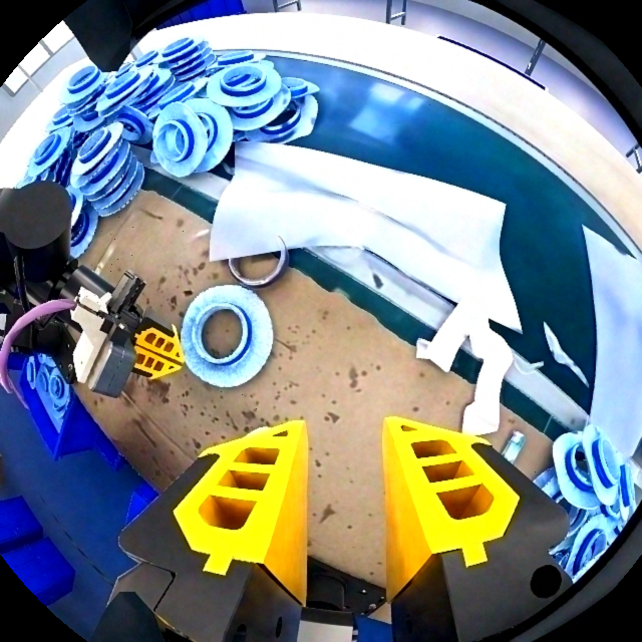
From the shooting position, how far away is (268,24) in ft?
1.793

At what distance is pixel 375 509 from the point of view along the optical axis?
0.284 meters

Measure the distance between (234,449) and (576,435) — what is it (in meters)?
0.481

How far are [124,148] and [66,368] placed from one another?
0.423 metres

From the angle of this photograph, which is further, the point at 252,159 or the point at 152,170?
the point at 152,170

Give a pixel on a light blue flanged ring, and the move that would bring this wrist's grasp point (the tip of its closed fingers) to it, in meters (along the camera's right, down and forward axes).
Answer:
(257,325), offset (-0.088, -0.032, 0.244)

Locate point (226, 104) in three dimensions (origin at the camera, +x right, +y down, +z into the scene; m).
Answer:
(-0.149, -0.340, 0.318)

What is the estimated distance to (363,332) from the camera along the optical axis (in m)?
0.327

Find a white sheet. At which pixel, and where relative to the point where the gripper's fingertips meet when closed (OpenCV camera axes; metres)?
(431,234), offset (0.143, -0.156, 0.249)

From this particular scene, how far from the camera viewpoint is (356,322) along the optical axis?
330 mm

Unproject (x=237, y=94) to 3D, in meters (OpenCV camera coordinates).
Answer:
(-0.135, -0.364, 0.319)

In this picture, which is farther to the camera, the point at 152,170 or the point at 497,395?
the point at 152,170

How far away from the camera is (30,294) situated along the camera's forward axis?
0.145 metres

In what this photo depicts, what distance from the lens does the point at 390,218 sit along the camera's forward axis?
349 mm

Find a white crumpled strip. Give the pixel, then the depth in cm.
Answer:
[480,335], 30.4 cm

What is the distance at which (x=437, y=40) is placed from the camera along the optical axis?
0.467 metres

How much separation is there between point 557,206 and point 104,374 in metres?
0.666

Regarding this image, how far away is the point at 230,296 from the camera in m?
0.345

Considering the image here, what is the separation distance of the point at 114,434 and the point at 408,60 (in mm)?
1009
